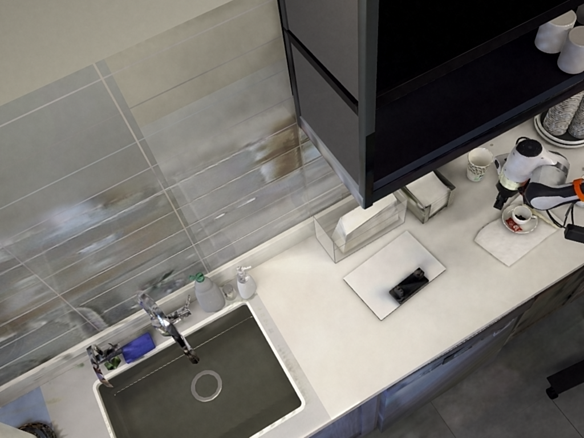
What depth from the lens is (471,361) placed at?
2247 millimetres

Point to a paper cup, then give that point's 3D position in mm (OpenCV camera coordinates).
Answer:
(481, 154), at (700, -237, 2103)

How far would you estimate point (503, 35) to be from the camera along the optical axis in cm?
119.0

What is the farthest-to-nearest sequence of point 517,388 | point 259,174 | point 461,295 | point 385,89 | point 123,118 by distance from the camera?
1. point 517,388
2. point 461,295
3. point 259,174
4. point 123,118
5. point 385,89

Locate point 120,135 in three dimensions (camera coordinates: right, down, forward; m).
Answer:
(-0.387, -0.188, 1.284)

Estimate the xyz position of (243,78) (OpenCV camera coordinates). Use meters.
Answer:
(-0.115, -0.332, 1.346)

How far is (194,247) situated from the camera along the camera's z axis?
1.780 meters

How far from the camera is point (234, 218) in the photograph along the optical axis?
5.811 feet

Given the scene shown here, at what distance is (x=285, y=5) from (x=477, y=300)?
118.6cm

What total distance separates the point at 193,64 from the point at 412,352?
114.4cm

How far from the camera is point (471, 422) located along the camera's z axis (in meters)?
2.517

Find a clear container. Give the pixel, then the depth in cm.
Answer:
[336, 249], 194.6 cm

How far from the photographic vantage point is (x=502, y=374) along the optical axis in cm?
260.7

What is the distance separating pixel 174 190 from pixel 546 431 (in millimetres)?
1973

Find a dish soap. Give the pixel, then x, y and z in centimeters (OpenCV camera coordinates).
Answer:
[203,291], at (-28.7, 23.5, 184.5)

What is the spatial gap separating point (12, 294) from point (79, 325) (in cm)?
31.4

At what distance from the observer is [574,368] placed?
2.452 meters

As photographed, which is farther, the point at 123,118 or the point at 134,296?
the point at 134,296

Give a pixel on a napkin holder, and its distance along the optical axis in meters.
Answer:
(422, 212), 2.018 meters

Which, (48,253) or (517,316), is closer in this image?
(48,253)

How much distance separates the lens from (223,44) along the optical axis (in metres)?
1.240
